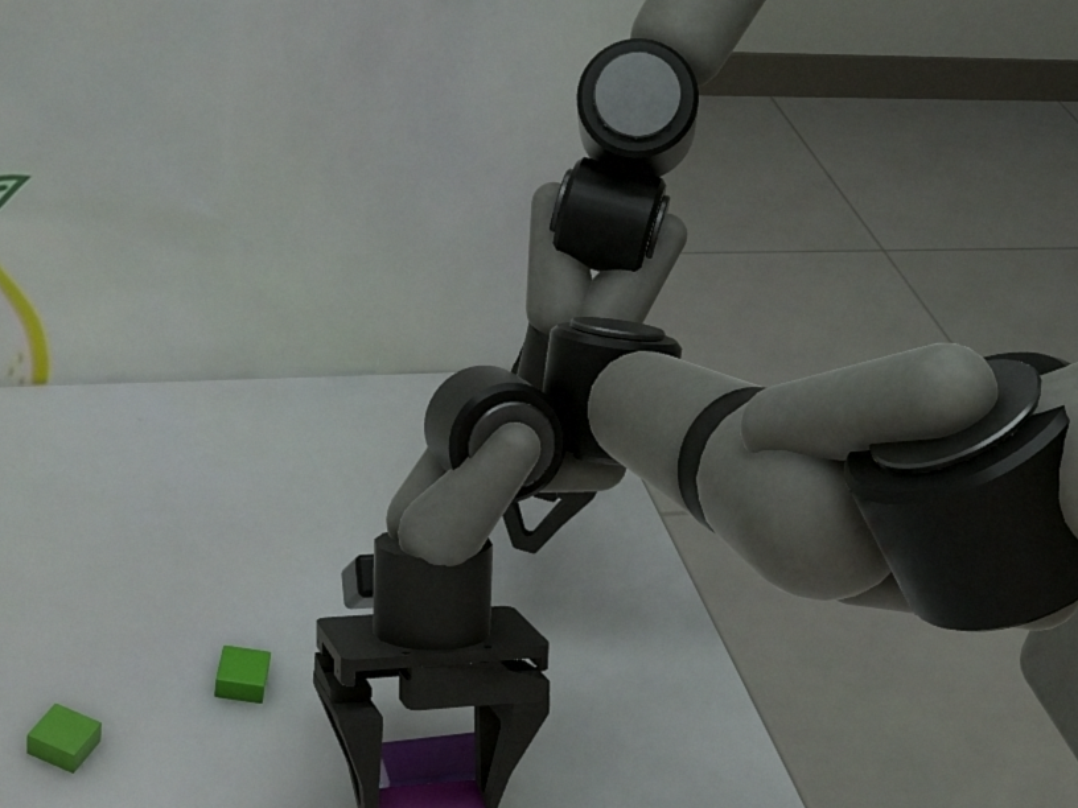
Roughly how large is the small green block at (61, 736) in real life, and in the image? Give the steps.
Real size ≈ 3.3 cm
Opposite edges: (35, 725), (92, 750)
Size in pixels = √((92 − 35)² + (750 − 725)²) = 62 px
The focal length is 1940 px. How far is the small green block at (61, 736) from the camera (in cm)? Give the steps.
Depth = focal length × real size / size in pixels = 1940 × 3.3 / 62 = 103.3 cm
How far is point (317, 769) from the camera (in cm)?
107.6
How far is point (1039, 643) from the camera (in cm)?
103.3
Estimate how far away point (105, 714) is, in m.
1.08
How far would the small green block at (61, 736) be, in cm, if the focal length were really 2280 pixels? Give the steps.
Depth = focal length × real size / size in pixels = 2280 × 3.3 / 62 = 121.4 cm
